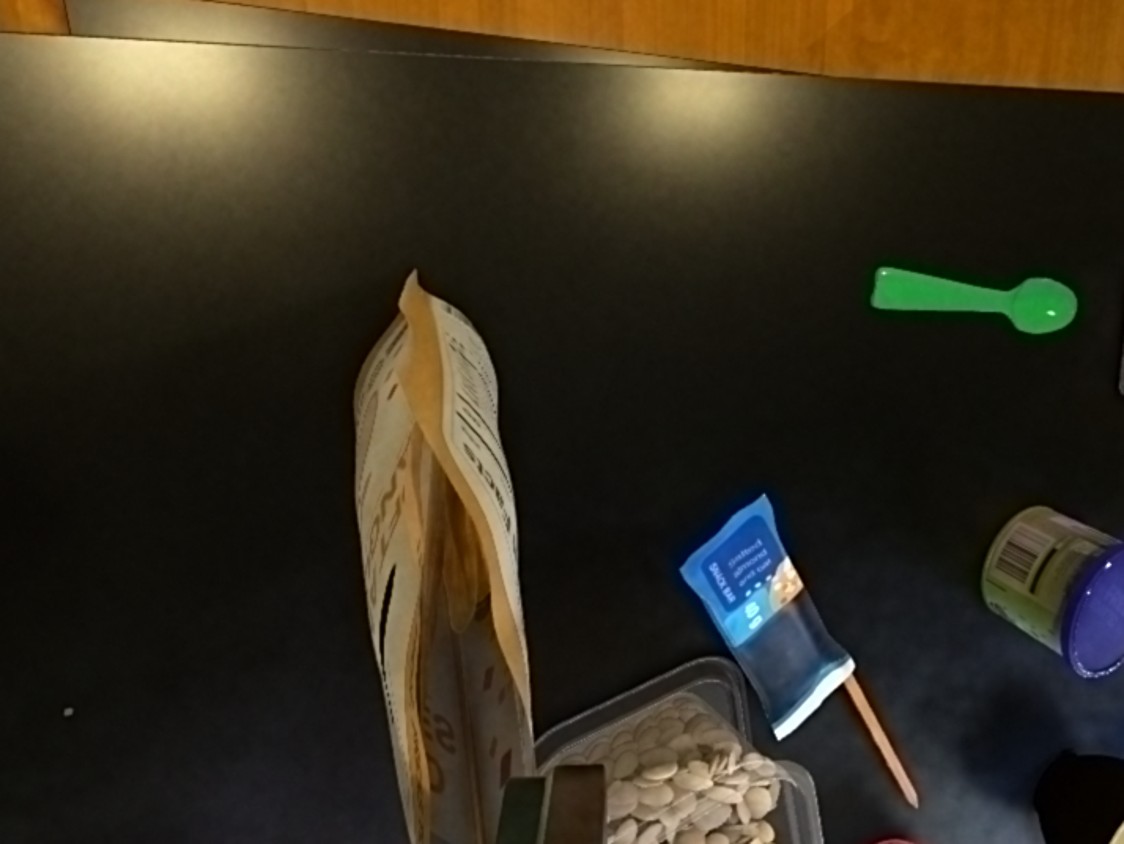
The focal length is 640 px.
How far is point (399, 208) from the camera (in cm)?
24.7
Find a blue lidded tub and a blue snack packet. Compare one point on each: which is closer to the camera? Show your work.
Blue lidded tub: at (1039, 591), depth ≈ 39.8 cm
Blue snack packet: at (750, 595), depth ≈ 33.8 cm
Depths: 33.8 < 39.8
Answer: blue snack packet
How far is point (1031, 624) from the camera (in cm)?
40.6
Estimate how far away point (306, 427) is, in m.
0.251
